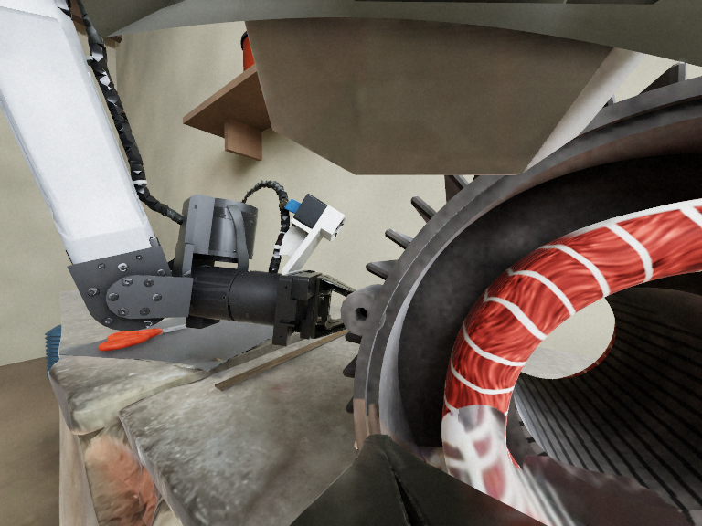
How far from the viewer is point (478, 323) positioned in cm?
9.8

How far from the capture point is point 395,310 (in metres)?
0.104

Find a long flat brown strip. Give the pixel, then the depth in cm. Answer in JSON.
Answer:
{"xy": [255, 373], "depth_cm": 40.4}

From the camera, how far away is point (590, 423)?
15.9 centimetres

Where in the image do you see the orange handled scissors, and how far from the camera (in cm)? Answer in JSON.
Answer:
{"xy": [122, 338], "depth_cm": 48.6}

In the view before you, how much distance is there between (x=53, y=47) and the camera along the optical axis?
17.7 centimetres

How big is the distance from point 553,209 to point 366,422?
0.406ft

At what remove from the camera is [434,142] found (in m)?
0.022

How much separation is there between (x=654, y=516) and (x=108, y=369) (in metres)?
0.568

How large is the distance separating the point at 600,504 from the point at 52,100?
1.291 feet

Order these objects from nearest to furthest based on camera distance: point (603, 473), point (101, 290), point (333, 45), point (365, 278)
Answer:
point (333, 45), point (603, 473), point (101, 290), point (365, 278)

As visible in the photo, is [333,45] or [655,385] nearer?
[333,45]

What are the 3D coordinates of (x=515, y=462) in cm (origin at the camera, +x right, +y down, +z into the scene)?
(7.9, 9.6, 12.3)

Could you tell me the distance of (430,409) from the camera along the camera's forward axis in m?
0.137

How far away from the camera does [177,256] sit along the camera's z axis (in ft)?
0.855

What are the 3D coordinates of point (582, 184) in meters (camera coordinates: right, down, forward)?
(0.100, -0.034, 0.111)

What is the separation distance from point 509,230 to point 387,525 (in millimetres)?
123

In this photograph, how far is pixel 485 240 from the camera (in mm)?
125

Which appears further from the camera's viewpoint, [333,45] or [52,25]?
[52,25]
